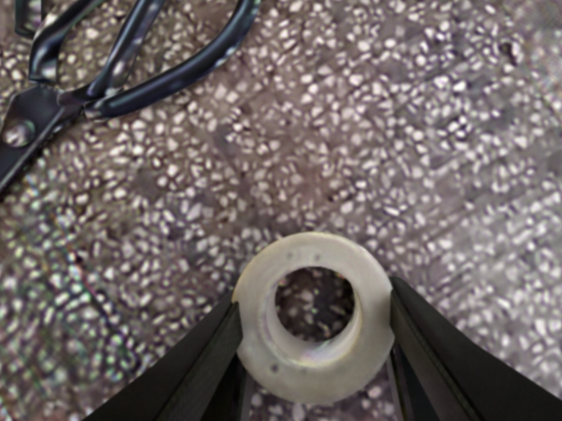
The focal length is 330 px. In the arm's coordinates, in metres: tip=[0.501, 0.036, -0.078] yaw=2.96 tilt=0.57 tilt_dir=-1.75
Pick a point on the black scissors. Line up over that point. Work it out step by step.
Black scissors: pixel (25, 133)
Where the gripper would land: (315, 295)
Error right in the image ~ -0.084 m
Error up in the image ~ 0.055 m
Image right, in the arm's axes = (cos(yaw), sin(yaw)) = (cos(2.96), sin(2.96)) = (-0.984, 0.181)
Image up, in the arm's axes = (-sin(yaw), cos(yaw)) = (-0.181, -0.984)
Move = error right * image right + error up * image up = -0.084 * (-0.984, 0.181) + 0.055 * (-0.181, -0.984) = (0.073, -0.069) m
Goal = tip + move = (0.501, 0.036) + (0.073, -0.069) = (0.574, -0.033) m
Length of the move = sqrt(0.073**2 + (-0.069)**2) = 0.100 m
Lined up to begin with (within 0.02 m)? 0.100 >= 0.02, so no
